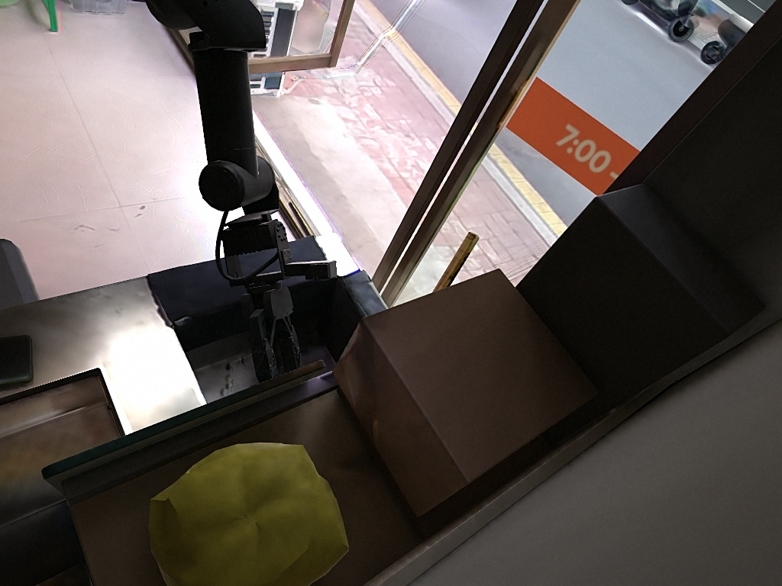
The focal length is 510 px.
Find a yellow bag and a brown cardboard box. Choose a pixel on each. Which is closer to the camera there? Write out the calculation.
Yellow bag: at (255, 526), depth ≈ 38.8 cm
Brown cardboard box: at (482, 359), depth ≈ 50.5 cm
Comparison: 38.8 < 50.5
Closer to the camera: yellow bag
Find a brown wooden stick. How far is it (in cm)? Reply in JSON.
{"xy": [469, 239], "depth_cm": 137.3}
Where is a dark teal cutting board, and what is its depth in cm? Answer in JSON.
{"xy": [243, 396], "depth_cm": 46.9}
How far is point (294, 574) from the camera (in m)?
0.38
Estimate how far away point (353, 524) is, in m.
0.50
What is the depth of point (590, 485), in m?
0.27
